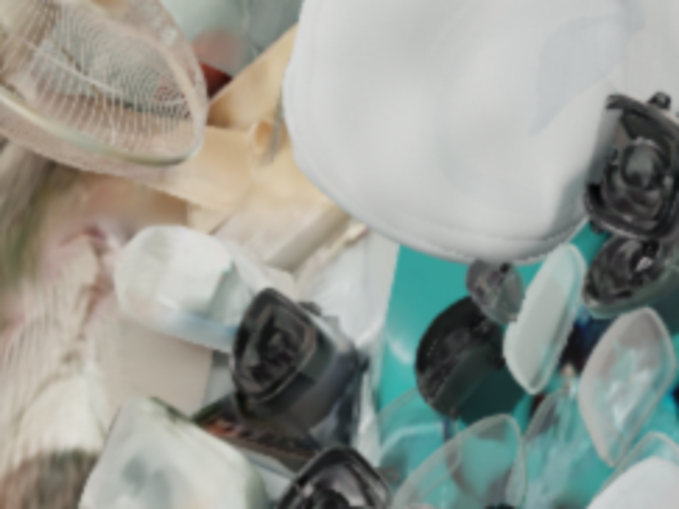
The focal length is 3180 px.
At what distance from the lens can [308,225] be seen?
3.16 metres

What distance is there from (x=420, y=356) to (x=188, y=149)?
12.04 inches

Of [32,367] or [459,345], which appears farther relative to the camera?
[32,367]

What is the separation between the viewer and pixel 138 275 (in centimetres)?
313.9

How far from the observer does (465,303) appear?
9.609 feet

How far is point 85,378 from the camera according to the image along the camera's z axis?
3.22m

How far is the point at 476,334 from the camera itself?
289.2 cm

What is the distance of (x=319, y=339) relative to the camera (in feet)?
10.05

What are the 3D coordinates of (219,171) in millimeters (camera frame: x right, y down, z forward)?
(-122, -83, 3216)

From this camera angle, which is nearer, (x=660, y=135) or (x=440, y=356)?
(x=660, y=135)

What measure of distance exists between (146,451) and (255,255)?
0.23m

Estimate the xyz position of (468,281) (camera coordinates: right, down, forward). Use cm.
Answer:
(11.6, 2.4, 286.8)

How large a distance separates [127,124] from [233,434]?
1.175ft

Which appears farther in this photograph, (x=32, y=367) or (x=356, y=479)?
(x=32, y=367)

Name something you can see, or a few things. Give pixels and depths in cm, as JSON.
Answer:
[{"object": "black housing", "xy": [646, 160], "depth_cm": 276.8}, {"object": "milky container", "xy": [160, 488], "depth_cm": 309.3}]

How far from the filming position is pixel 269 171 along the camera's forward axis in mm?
3214

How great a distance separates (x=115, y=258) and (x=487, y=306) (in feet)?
1.83

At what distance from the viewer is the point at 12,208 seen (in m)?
3.34
